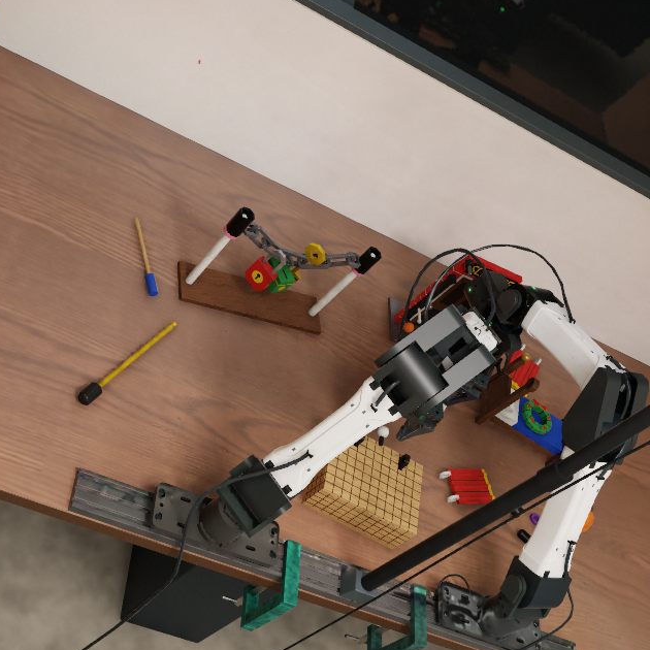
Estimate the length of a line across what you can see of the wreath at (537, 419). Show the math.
Actual span: about 6.7 cm
Edges: (529, 400), (543, 433)
Span in the image = sqrt((543 - 529)^2 + (433 - 400)^2) = 36 px
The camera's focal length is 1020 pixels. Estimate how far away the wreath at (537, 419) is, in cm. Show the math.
Distance = focal length * actual span / span in the image = 1020 * 6.7 / 36 = 189.8 cm
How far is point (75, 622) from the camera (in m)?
2.098
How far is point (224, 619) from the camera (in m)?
2.095
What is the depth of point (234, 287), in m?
1.760
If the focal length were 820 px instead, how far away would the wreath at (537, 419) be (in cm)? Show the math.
Distance = focal length * actual span / span in the image = 820 * 6.7 / 36 = 152.6 cm
